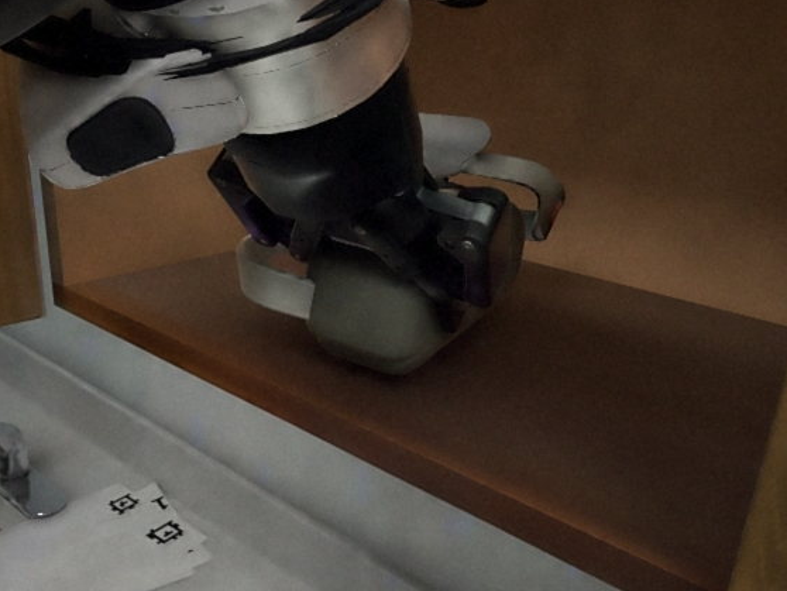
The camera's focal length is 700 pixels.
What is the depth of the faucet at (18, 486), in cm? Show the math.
Real span ≈ 6.4 cm
Edges: (7, 500), (35, 468)
Span in the image = √((35 − 7)² + (500 − 468)²) = 43 px
Depth = focal length × real span ÷ span in the image = 700 × 6.4 ÷ 43 = 104.2 cm
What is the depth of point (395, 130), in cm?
25.0
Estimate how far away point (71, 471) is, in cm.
113.3
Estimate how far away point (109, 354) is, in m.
1.14
